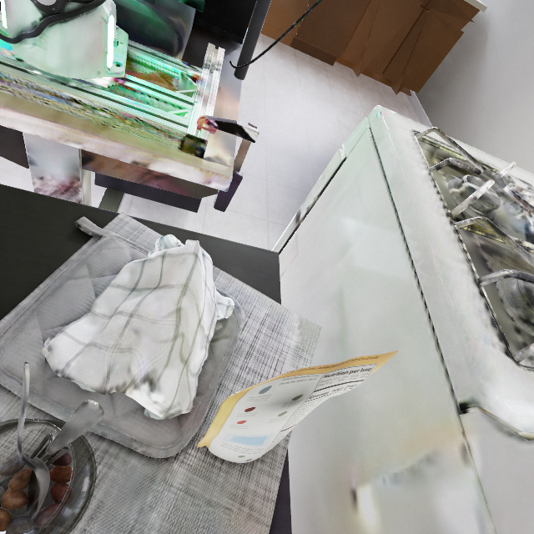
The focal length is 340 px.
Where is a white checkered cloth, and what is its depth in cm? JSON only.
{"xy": [155, 329], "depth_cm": 31.2}
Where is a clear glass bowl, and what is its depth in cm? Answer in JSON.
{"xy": [77, 496], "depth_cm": 22.9}
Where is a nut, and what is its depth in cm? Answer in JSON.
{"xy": [15, 465], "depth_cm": 27.8}
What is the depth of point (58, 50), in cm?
50.8
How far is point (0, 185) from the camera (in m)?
0.43
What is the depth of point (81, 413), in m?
0.20
